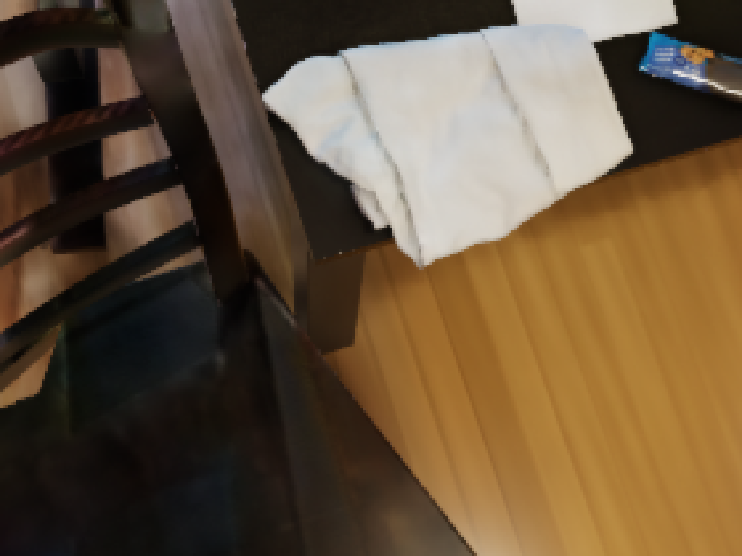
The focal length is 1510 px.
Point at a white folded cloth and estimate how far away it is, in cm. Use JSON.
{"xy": [486, 128], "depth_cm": 148.5}
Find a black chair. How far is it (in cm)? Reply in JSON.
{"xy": [192, 507], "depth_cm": 167.0}
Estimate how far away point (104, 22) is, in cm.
125.4
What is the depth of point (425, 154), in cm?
146.5
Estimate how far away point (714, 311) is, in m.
2.274
